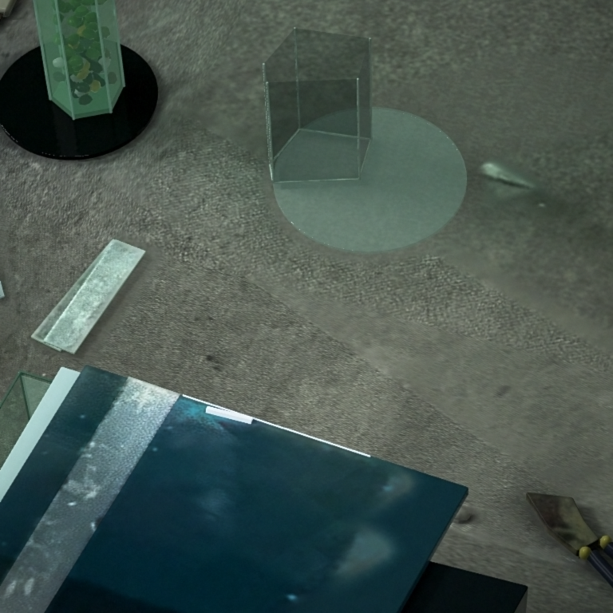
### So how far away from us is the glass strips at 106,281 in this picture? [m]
Roughly 2.37 m from the viewpoint.

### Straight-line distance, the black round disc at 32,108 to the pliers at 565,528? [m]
That's roughly 0.76 m.

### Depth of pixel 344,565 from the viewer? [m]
Close to 1.93 m.

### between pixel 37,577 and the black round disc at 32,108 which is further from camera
The black round disc at 32,108, I'd say.

